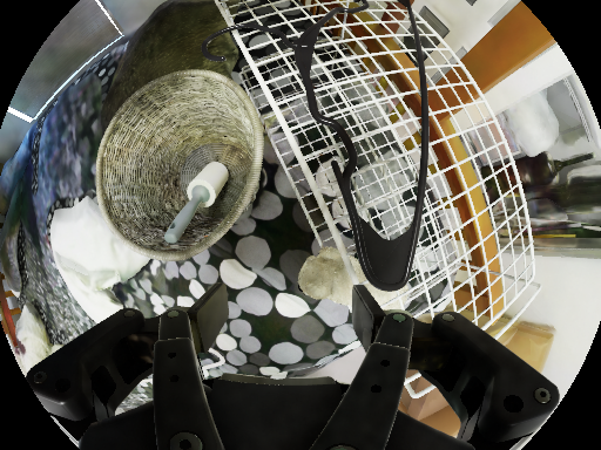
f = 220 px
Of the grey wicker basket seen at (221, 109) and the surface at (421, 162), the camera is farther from the grey wicker basket seen at (221, 109).
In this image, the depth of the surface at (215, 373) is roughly 47 centimetres.
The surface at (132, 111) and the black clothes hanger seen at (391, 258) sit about 42 centimetres from each other.
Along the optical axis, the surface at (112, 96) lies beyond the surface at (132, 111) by 13 centimetres.
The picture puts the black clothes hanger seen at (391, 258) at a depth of 16 centimetres.
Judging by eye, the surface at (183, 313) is 7 centimetres from the camera.
